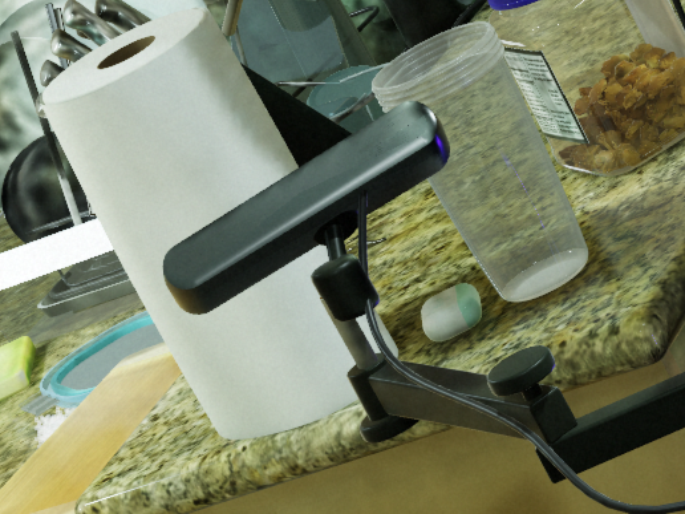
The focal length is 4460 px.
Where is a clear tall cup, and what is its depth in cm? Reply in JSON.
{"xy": [486, 182], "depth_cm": 318.1}
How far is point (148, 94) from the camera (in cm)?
317.2
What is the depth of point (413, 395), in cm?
238.4
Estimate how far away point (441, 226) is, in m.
3.502
